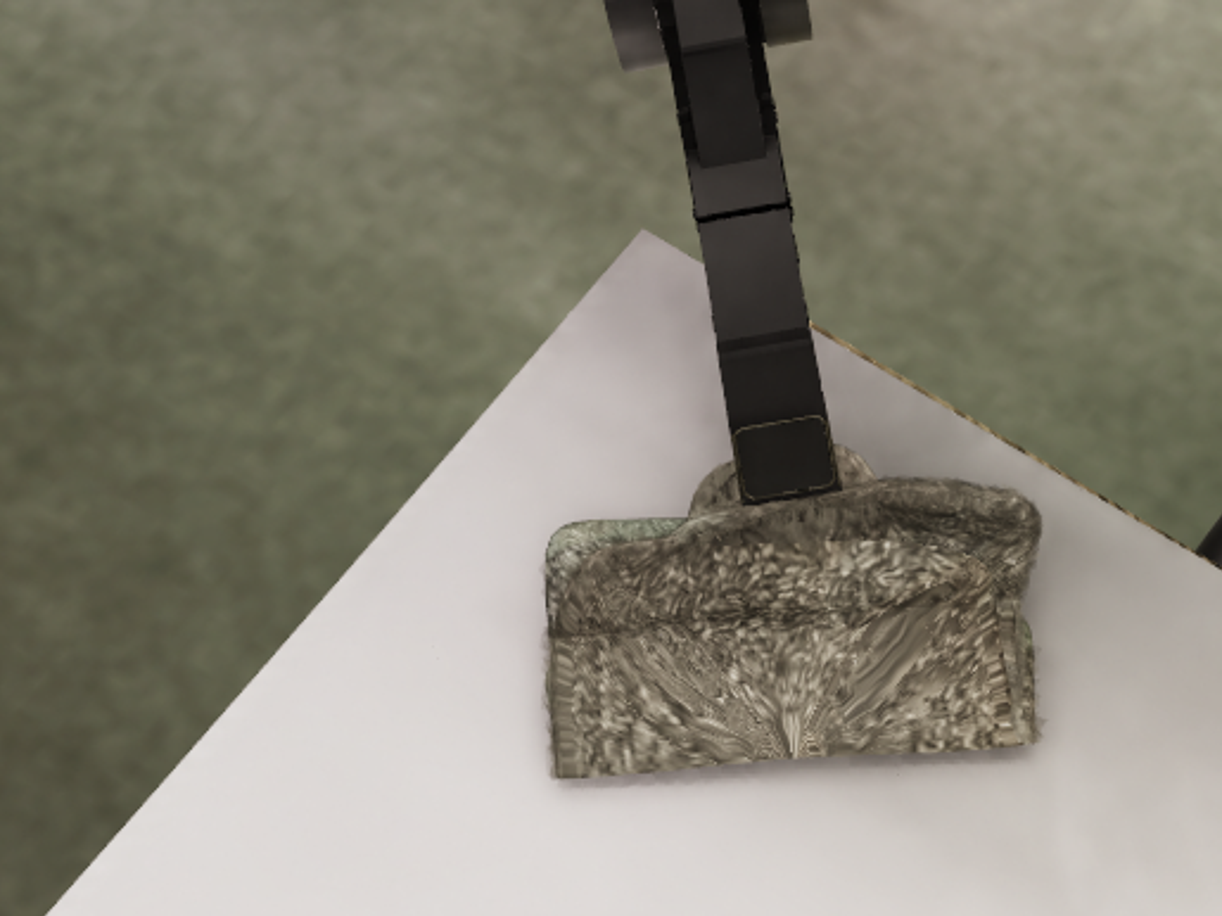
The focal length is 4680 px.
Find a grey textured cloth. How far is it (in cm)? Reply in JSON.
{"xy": [753, 644], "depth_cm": 127.0}
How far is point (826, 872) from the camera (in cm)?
124.8
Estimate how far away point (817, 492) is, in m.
1.251
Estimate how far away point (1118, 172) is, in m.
2.132
